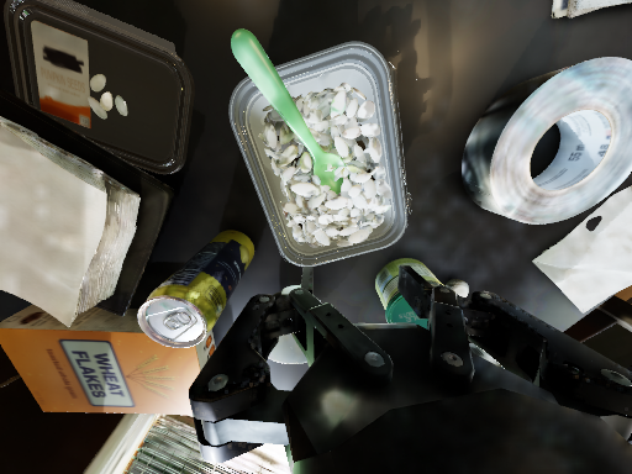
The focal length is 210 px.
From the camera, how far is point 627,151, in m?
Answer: 0.209m
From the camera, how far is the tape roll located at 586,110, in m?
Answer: 0.199m
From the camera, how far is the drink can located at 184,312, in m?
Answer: 0.165m
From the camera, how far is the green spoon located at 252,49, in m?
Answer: 0.152m
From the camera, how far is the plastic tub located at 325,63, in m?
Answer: 0.170m
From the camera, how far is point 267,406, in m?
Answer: 0.065m
